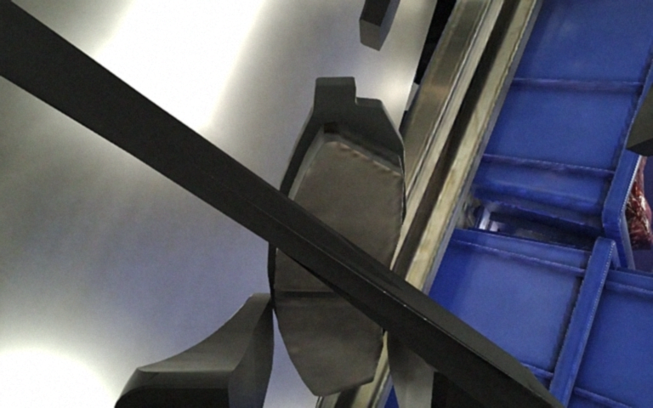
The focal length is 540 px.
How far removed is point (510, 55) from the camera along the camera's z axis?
1.889 ft

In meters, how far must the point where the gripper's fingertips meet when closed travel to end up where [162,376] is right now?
0.077

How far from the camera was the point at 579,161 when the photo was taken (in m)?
0.555

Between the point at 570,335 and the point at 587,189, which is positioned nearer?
the point at 570,335

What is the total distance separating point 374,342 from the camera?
0.167m

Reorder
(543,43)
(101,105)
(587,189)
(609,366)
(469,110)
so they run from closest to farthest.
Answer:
(101,105) < (609,366) < (587,189) < (469,110) < (543,43)

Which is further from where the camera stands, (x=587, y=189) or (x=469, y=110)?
(x=469, y=110)

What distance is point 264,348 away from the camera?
0.159 m

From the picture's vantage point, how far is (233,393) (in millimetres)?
113

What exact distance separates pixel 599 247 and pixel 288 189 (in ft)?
1.518

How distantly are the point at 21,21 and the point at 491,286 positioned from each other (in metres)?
0.580

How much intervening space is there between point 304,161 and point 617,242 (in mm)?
518

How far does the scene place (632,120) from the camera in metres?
0.544

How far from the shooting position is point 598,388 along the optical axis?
1.574 ft

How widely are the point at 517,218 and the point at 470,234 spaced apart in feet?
0.296

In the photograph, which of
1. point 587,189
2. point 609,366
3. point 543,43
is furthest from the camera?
point 543,43

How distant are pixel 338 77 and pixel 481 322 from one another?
48.2cm

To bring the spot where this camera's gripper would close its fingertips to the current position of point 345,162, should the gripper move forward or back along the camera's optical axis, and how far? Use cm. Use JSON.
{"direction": "back", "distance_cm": 5.1}

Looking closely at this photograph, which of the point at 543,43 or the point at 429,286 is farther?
the point at 543,43

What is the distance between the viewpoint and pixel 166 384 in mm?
107

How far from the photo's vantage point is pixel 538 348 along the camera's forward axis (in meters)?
0.516

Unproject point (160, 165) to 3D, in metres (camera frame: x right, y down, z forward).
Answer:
(-0.009, -0.002, 0.031)

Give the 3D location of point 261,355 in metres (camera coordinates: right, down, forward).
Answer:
(-0.019, 0.044, 0.156)

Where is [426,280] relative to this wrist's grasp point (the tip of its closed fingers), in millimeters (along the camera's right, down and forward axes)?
(94, 35, 337)

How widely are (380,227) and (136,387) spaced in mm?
68

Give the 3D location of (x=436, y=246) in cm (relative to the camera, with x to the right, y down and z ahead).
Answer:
(10.7, 4.1, 52.1)

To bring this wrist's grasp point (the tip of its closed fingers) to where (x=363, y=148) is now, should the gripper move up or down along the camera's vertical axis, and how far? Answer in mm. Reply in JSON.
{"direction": "up", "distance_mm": 51}
